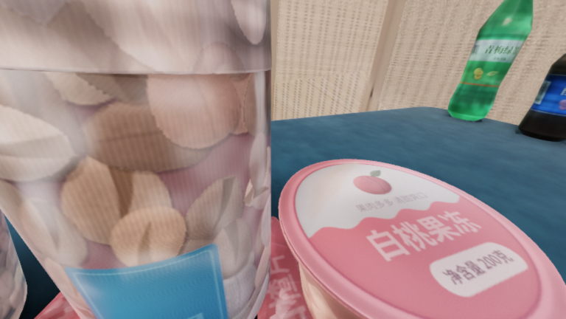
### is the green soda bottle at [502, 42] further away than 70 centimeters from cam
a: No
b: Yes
a

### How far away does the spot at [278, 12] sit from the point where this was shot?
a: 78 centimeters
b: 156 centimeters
a

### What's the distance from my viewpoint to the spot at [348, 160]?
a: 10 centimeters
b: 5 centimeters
a

